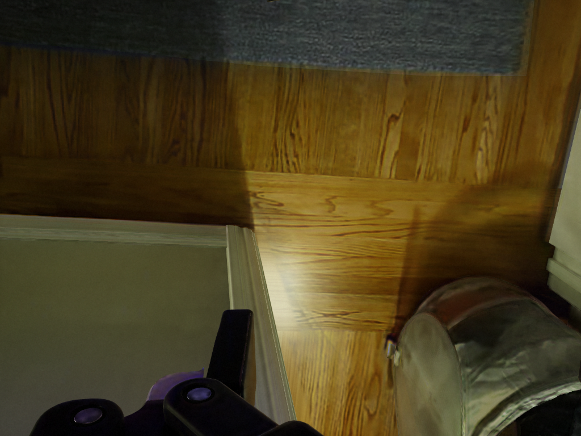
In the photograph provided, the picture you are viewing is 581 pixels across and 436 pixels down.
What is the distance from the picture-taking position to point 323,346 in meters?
1.559

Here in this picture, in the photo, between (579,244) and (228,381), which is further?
(579,244)

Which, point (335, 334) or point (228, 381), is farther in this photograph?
point (335, 334)

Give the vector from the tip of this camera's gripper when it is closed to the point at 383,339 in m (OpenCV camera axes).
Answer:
(0.215, 0.295, 1.411)

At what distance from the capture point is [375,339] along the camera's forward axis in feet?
5.161

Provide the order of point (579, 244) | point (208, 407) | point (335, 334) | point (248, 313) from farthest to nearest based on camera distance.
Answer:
point (335, 334) > point (579, 244) > point (248, 313) > point (208, 407)

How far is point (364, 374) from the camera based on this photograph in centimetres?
160.0

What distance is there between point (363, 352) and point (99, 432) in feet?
5.040

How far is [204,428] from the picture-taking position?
9.7cm

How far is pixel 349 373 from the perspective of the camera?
1594 millimetres

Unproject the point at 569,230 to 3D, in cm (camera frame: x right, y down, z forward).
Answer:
(67.9, 3.0, 143.9)

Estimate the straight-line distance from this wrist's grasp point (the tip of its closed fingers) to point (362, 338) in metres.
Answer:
1.440

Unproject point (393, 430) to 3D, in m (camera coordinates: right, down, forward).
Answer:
(0.290, 0.599, 1.666)

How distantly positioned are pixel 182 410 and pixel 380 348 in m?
1.537

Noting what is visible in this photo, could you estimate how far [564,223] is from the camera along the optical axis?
146.1cm

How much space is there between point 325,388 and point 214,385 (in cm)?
155.4

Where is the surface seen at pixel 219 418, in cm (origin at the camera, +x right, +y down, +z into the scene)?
(-1.2, 3.3, 9.9)

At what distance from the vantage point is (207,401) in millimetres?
104

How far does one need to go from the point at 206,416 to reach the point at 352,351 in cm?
152.1

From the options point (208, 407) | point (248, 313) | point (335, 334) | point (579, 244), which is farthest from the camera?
point (335, 334)

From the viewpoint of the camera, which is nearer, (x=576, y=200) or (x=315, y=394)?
(x=576, y=200)

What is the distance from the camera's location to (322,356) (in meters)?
1.568

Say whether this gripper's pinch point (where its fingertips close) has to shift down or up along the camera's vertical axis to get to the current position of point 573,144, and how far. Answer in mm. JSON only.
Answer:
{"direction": "up", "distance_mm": 208}

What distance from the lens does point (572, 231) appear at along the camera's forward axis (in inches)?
56.21

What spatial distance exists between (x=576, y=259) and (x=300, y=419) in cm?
82.2

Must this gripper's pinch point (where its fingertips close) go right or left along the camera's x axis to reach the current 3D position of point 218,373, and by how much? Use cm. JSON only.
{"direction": "left", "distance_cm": 4.7}
